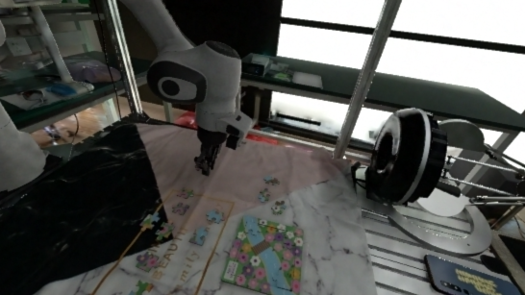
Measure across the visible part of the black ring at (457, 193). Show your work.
Physical size: about 27.2 cm
Endpoints: (428, 247), (486, 144)
Size in the image = sqrt((486 - 428)^2 + (247 - 144)^2) = 118 px
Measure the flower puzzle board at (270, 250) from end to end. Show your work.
Physical size: about 14.6 cm
Endpoints: (259, 292), (278, 223)
Size in the image = sqrt((278 - 259)^2 + (292 - 223)^2) = 72 px
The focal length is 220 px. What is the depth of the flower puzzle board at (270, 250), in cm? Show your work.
Depth = focal length * physical size / size in the image = 220 * 14.6 / 72 = 44.6 cm
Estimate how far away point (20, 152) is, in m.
0.513
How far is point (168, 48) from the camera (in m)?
0.444
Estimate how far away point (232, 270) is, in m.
0.422
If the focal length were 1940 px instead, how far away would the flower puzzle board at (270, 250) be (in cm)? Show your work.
Depth = focal length * physical size / size in the image = 1940 * 14.6 / 72 = 393.4 cm
